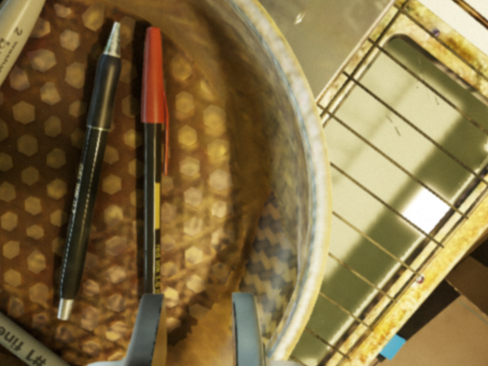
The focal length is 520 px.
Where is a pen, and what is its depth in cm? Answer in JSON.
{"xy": [70, 291], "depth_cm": 25.4}
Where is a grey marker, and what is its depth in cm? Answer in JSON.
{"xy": [31, 350], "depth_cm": 25.7}
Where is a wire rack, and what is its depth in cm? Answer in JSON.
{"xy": [460, 221], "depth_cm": 37.2}
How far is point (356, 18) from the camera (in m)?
0.240
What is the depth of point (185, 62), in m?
0.244
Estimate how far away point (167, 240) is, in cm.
25.7
